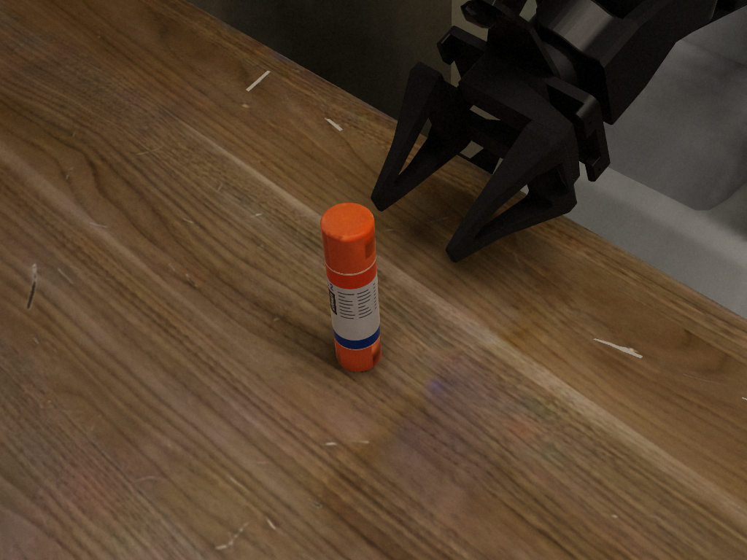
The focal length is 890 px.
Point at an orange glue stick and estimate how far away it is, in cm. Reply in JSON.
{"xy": [355, 341], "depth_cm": 48.2}
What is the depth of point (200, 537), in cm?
43.9
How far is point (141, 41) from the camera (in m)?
0.74
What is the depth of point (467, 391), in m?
0.49
